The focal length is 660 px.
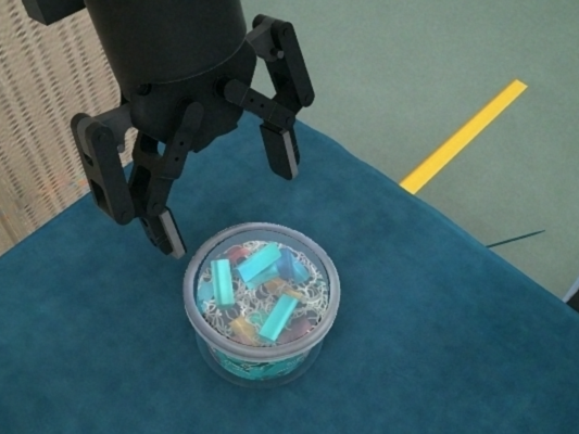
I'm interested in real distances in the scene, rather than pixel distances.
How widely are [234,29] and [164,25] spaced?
1.51 inches

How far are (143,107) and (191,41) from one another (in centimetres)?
4.7

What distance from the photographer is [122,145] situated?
337mm

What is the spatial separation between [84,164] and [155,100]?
2.07 inches

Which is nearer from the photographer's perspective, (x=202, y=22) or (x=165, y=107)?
(x=202, y=22)

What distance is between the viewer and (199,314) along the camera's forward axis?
42.5 centimetres

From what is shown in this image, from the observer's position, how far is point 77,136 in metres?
0.337

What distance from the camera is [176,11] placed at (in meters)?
0.301

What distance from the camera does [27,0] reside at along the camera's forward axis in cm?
35.3

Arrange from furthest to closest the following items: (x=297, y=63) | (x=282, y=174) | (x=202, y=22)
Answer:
(x=282, y=174), (x=297, y=63), (x=202, y=22)

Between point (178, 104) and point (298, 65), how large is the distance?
0.085 m

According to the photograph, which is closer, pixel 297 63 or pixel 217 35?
pixel 217 35

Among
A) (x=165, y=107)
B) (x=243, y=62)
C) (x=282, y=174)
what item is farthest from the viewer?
(x=282, y=174)

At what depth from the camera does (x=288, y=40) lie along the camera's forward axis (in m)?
0.382

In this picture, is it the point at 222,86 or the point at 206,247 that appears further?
the point at 206,247

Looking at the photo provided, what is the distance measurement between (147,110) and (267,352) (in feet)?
0.557

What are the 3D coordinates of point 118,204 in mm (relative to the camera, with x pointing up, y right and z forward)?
(7, -91, 349)

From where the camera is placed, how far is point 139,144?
371 mm

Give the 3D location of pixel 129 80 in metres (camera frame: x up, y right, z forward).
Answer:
(0.068, -0.080, 0.328)

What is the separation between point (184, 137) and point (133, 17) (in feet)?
0.241

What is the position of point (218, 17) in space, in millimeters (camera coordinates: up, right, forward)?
(95, -34, 315)

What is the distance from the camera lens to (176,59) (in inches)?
12.37

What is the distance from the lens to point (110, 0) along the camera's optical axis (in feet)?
0.977
